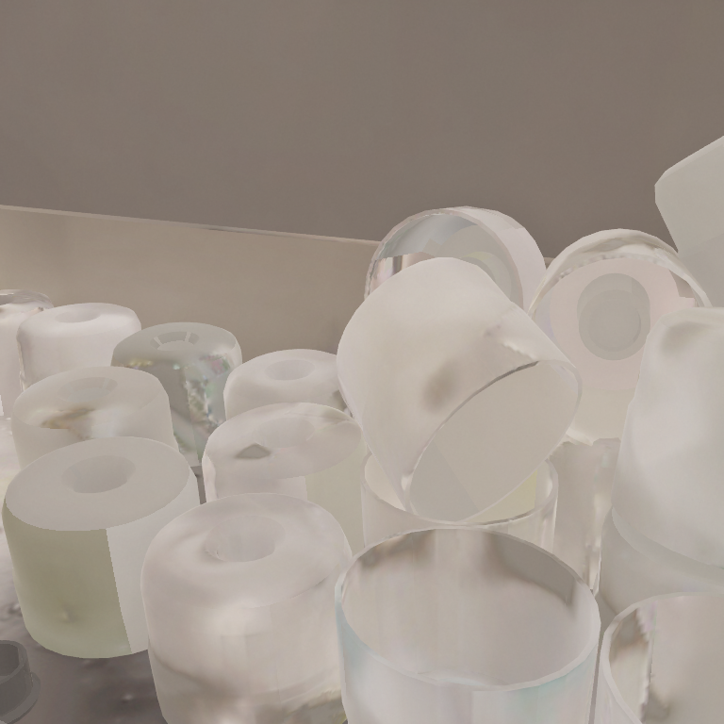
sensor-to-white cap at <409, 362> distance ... 207 mm
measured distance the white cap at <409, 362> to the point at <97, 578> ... 109 mm
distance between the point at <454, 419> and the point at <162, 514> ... 100 mm
